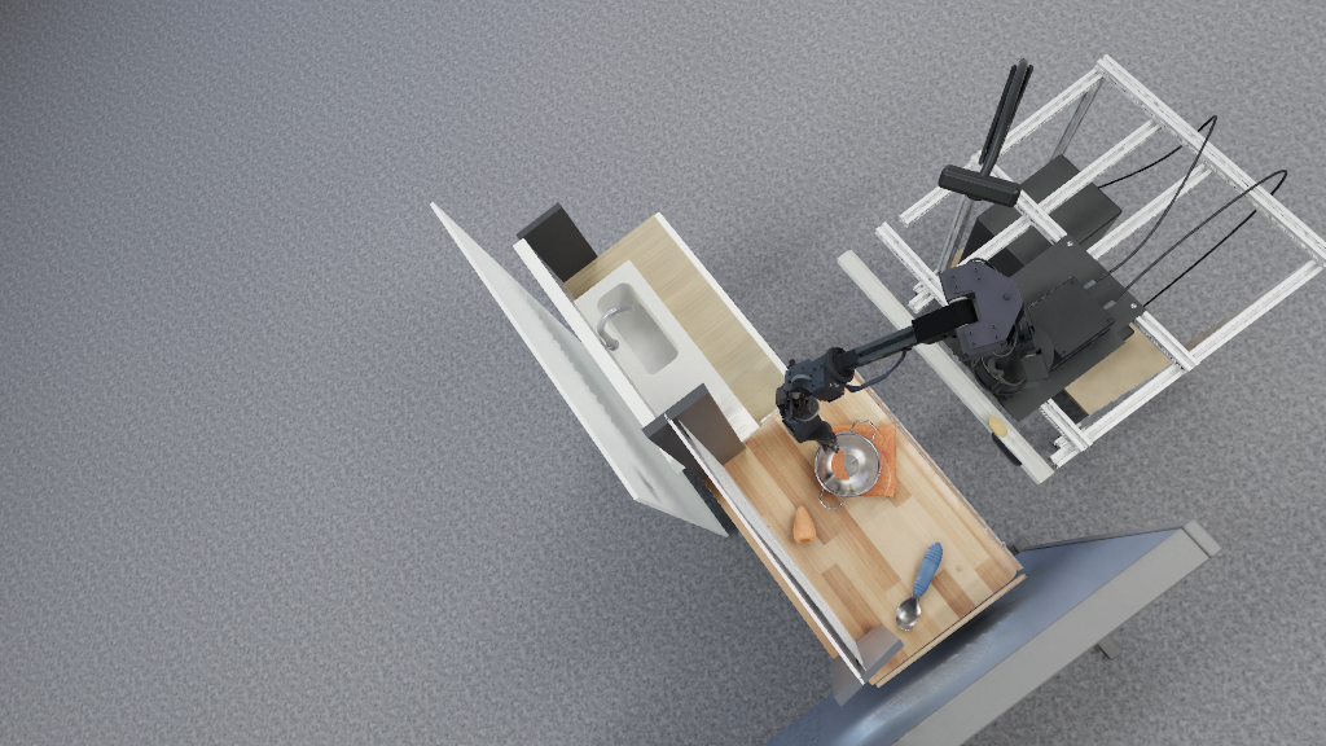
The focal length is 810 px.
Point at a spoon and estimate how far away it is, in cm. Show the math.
Pixel: (908, 614)
Endpoints: (901, 627), (941, 546)
Span in pixels = sqrt((941 - 901)^2 + (627 - 546)^2) = 90 px
True span: about 13.1 cm
Distance from the camera = focal length * true span / span in pixels = 810 * 13.1 / 90 = 117.9 cm
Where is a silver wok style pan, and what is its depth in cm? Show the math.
Pixel: (861, 468)
Endpoints: (814, 468), (880, 459)
Span in pixels = sqrt((880 - 814)^2 + (468 - 459)^2) = 67 px
True span: about 9.7 cm
Distance from the camera = focal length * true span / span in pixels = 810 * 9.7 / 67 = 117.3 cm
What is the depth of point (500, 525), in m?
1.955
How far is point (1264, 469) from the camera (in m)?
1.662
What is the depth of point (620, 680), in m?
1.812
